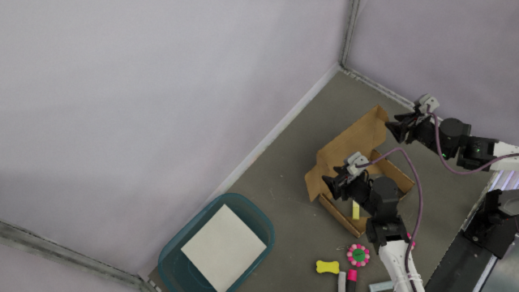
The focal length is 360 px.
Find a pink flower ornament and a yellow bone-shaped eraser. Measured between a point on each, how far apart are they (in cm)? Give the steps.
Pink flower ornament: pixel (354, 257), depth ~ 115.2 cm
Yellow bone-shaped eraser: pixel (329, 265), depth ~ 114.3 cm
Difference in the image plane ~ 8.6 cm
Depth difference = 115.2 - 114.3 = 0.9 cm
Distance = sqrt(difference in the image plane**2 + depth difference**2) = sqrt(8.6**2 + 0.9**2) = 8.6 cm
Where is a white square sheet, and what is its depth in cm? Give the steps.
Location: (218, 244)
Edge pixels: (200, 272), (246, 225)
Size in the image = sqrt((246 - 200)**2 + (272 - 225)**2) = 66 px
Actual size ~ 21.0 cm
Depth = focal length * actual size / size in the image = 360 * 21.0 / 66 = 114.5 cm
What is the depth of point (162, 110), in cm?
81.3
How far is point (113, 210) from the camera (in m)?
0.883
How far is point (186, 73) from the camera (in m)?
0.805
